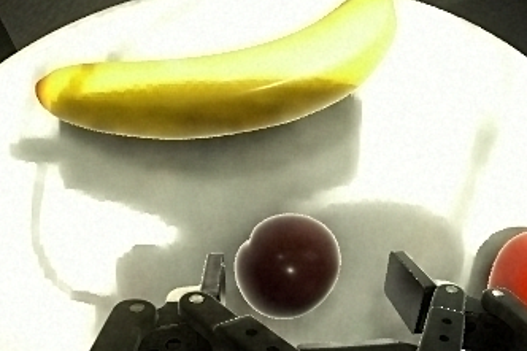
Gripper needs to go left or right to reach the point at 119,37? Left.
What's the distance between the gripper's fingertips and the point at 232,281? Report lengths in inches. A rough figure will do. About 2 inches.
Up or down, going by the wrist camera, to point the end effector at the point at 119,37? Up.
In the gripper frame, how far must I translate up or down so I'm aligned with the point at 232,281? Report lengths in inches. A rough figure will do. Down 1 inch.
